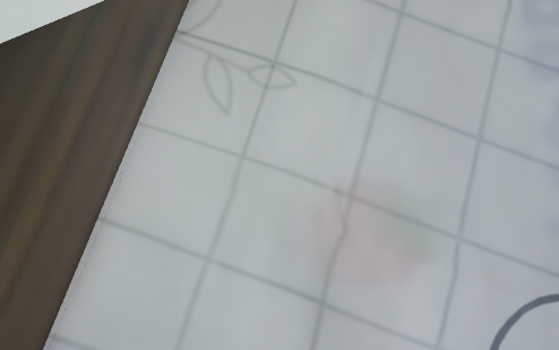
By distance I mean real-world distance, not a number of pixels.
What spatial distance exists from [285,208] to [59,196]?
138mm

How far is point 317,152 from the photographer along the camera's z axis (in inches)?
15.89

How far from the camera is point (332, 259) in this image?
382 millimetres

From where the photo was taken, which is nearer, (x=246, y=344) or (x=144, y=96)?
(x=246, y=344)

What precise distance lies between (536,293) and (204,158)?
21.7 centimetres

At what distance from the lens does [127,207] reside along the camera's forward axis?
1.234ft

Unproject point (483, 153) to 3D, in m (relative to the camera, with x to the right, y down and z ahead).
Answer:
(0.131, -0.014, 0.418)

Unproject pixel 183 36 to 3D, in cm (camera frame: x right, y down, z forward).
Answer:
(-6.2, -8.9, 42.0)

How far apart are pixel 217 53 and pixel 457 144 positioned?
0.165m

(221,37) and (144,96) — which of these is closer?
(144,96)

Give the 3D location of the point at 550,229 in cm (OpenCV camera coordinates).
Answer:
(16.9, 3.4, 40.6)

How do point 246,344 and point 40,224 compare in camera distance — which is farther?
point 246,344

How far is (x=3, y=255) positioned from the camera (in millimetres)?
260

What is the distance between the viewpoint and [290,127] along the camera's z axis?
0.407 m

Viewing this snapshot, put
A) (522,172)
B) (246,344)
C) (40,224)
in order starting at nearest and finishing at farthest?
(40,224) → (246,344) → (522,172)

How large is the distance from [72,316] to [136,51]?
149mm

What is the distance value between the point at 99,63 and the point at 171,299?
0.137 meters

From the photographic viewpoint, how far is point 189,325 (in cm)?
35.8

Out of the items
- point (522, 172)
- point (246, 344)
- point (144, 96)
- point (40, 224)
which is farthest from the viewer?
point (522, 172)

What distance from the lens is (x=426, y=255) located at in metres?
0.391

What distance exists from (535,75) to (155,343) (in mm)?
303

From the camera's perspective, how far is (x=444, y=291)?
0.385 m

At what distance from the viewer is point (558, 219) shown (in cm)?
40.9
